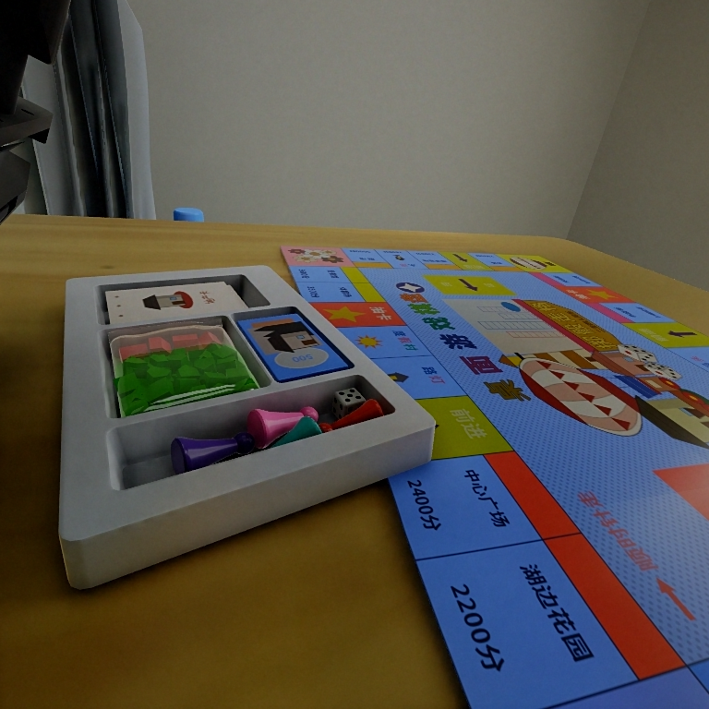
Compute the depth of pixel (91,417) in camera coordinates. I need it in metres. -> 0.132 metres from the camera.
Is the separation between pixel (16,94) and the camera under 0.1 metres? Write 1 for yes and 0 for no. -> 0
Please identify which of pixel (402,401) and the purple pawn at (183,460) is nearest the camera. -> Looks like the purple pawn at (183,460).
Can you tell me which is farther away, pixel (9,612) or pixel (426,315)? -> Pixel (426,315) is the farther one.
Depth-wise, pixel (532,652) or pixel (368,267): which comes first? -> Pixel (532,652) is the nearer one.
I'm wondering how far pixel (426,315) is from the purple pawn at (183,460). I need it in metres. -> Just about 0.189 metres.
